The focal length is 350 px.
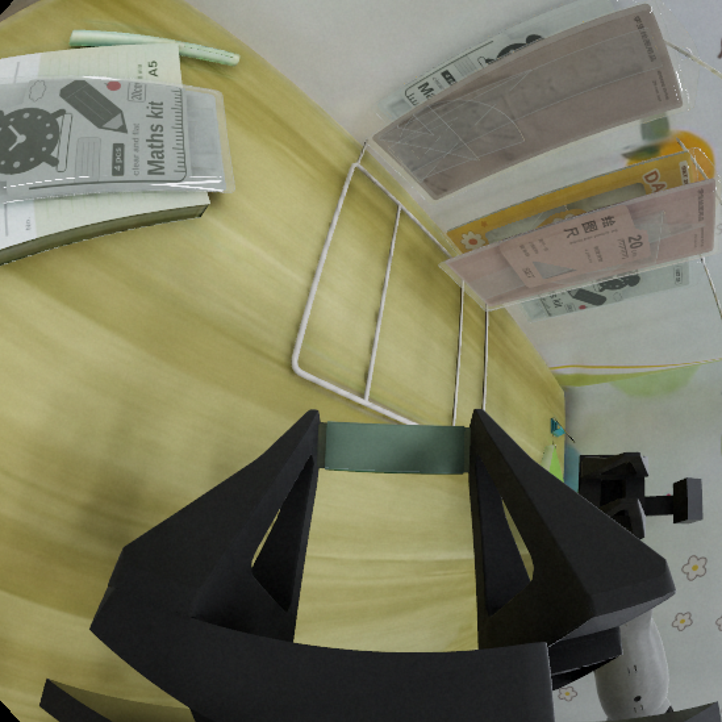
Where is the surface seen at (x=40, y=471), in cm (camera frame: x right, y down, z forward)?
(-14.5, 4.9, 10.8)

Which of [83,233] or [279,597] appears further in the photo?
[83,233]

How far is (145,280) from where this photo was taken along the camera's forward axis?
6.28 inches

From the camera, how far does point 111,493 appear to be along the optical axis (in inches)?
5.15

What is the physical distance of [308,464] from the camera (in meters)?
0.11

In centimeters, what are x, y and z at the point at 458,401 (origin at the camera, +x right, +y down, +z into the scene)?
(10.1, 4.3, 35.7)

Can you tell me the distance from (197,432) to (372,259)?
199 mm

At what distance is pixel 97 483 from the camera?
0.13 meters

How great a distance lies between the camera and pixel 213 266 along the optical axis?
0.19 meters

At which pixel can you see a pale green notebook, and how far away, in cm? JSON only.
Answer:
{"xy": [15, 237], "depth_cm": 9.7}

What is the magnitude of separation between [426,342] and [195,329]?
0.710ft

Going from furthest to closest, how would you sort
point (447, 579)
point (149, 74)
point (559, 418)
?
point (559, 418) → point (447, 579) → point (149, 74)

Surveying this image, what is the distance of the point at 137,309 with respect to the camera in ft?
0.51

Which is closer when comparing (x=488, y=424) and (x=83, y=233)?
(x=488, y=424)

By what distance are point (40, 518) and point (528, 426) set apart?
57.0cm

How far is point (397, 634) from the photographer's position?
0.24 m

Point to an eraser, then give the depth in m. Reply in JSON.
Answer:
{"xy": [382, 442], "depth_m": 0.110}

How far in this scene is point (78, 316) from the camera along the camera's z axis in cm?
13.2

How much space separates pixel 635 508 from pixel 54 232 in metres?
0.39

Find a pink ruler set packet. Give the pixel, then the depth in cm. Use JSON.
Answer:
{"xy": [489, 276], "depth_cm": 26.4}

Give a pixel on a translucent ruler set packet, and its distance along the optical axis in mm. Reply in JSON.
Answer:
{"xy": [443, 149], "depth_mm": 219}
